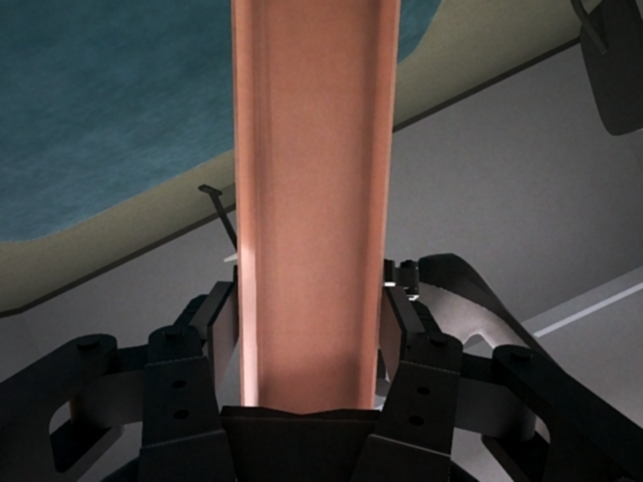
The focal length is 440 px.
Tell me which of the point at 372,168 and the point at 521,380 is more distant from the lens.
point at 372,168
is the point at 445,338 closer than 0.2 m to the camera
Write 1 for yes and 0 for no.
1
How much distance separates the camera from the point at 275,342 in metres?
0.168
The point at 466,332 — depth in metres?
0.475
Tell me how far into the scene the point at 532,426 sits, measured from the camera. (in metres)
0.103
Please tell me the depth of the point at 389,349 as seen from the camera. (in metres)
0.134
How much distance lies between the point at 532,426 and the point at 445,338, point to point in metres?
0.028
